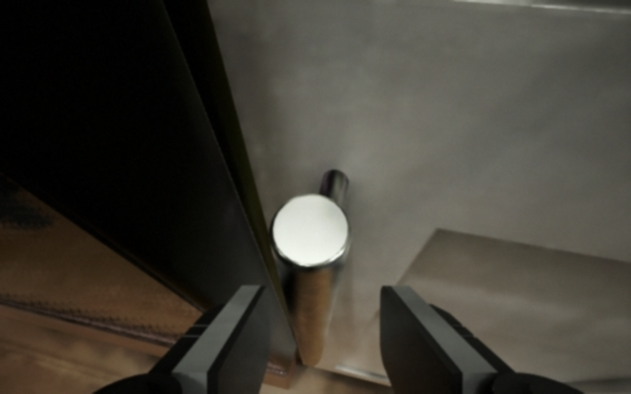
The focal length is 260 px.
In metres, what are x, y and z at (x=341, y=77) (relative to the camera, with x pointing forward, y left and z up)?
(0.049, -0.005, 0.022)

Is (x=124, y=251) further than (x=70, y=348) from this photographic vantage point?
No

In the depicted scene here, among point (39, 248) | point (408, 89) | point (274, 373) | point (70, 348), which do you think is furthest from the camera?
point (70, 348)

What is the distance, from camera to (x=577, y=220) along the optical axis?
65 millimetres

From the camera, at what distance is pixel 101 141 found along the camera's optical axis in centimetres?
4.6

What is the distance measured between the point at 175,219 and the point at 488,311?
0.517 feet

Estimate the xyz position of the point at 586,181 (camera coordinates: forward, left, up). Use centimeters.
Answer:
(5.5, -5.7, 0.3)

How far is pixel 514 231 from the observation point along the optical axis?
0.239 ft

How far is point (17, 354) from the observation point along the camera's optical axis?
0.615m

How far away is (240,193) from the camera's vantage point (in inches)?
4.34

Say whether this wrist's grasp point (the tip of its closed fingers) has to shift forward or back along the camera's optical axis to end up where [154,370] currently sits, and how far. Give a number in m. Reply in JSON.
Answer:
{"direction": "back", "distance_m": 0.025}

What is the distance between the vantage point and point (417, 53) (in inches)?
1.70

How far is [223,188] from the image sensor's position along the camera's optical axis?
89 mm

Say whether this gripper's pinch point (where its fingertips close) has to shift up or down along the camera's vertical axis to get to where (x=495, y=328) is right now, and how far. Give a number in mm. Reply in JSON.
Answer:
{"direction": "down", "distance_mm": 44}

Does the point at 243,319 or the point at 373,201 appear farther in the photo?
the point at 373,201

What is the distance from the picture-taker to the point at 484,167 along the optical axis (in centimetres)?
5.8

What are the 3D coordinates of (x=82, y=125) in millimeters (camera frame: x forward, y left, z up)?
(42, 37, 11)

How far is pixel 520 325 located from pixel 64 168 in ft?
0.658

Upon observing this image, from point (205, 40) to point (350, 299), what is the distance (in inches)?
5.32

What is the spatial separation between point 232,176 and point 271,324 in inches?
6.20

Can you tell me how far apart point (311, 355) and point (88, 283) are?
8.8 centimetres

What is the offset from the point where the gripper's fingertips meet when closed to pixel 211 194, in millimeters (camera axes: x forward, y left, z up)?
(15, 35, 35)

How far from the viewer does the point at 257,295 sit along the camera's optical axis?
64mm

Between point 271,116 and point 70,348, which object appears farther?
point 70,348

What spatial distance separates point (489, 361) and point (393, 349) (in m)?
0.022

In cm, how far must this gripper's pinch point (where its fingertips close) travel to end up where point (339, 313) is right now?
11.6

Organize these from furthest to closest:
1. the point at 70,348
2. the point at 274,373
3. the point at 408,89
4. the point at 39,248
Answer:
the point at 70,348
the point at 274,373
the point at 39,248
the point at 408,89
